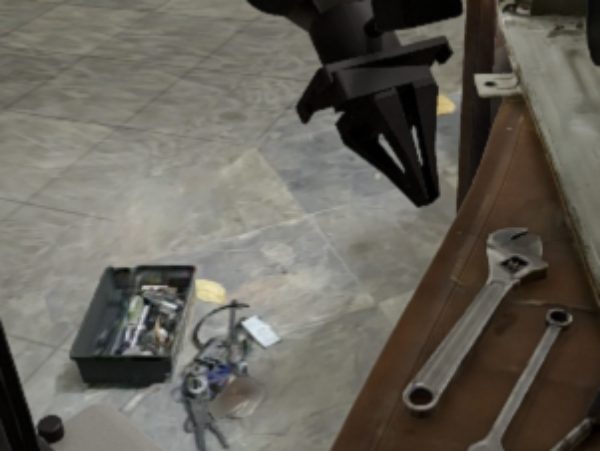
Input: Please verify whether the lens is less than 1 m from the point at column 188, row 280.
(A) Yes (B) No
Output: B
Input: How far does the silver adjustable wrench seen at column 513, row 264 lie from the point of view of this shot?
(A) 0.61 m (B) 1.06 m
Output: A
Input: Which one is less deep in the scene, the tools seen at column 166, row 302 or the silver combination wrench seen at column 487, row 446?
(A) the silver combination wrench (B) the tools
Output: A
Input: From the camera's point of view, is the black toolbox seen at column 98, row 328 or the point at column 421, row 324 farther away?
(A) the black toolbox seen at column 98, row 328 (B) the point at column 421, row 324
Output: A
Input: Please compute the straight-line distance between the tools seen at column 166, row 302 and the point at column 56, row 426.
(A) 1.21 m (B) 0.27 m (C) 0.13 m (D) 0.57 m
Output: D
